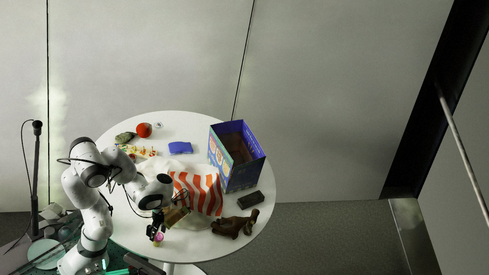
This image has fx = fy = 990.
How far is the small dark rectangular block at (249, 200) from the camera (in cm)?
476.7
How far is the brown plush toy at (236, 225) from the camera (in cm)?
449.8
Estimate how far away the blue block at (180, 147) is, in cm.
495.0
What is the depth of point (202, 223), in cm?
448.1
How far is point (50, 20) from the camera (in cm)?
468.4
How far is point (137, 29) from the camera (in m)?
4.81
